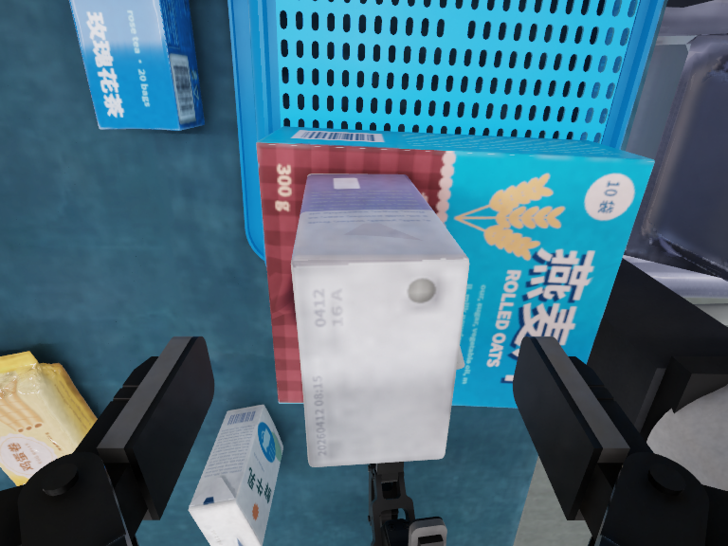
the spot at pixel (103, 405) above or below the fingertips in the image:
below
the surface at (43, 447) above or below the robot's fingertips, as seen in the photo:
below
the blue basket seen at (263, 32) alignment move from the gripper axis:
left by 5cm, then up by 8cm
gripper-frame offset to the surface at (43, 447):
left by 31cm, then down by 26cm, then forward by 17cm
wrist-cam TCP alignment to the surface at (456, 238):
right by 4cm, then up by 0cm
